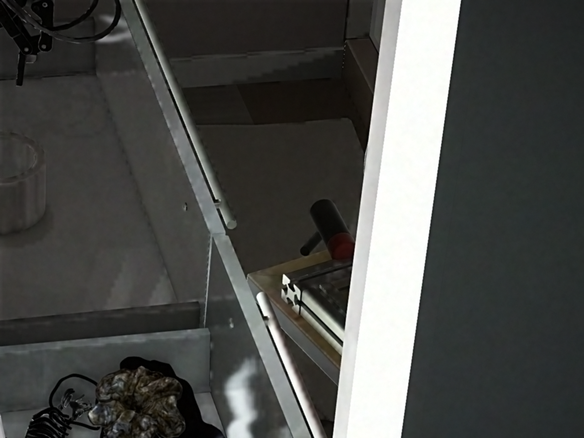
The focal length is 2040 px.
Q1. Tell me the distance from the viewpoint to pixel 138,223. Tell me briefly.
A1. I'd estimate 2.64 m.

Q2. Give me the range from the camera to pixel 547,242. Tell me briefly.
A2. Depth: 1.23 m.

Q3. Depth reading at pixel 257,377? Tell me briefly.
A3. About 2.14 m from the camera.

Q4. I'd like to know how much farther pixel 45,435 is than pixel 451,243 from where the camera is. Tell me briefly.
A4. Close to 1.02 m.

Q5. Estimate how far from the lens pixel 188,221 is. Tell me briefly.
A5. That's 2.40 m.

